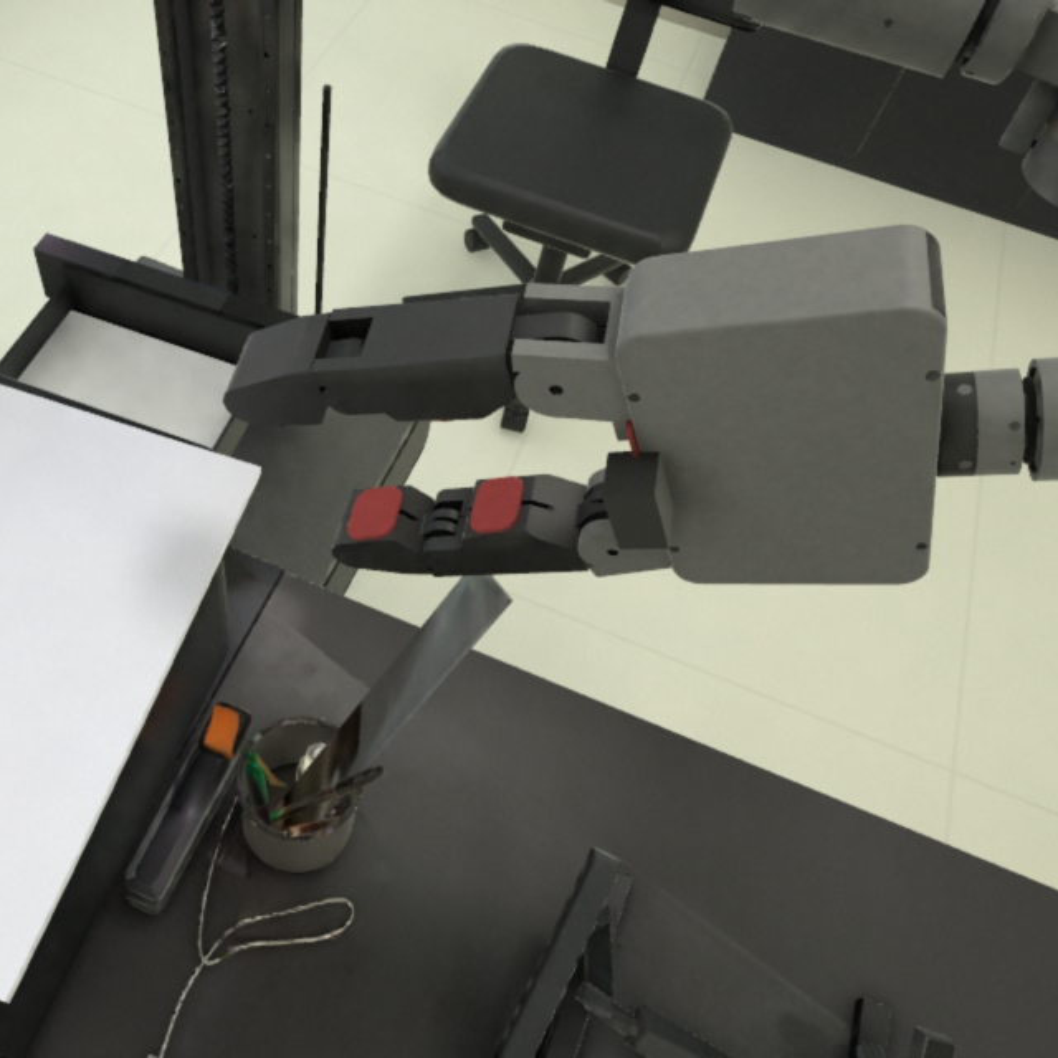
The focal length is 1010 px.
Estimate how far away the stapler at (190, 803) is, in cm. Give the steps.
Real size ≈ 16.0 cm
Edges: (136, 907), (241, 707)
Apparent size = √((241 − 136)² + (907 − 707)²) = 226 px
Distance from the camera = focal length × real size / apparent size = 1010 × 16.0 / 226 = 71.5 cm
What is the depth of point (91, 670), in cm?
51.0
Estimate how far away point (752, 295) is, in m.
0.367
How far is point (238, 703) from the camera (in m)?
0.841
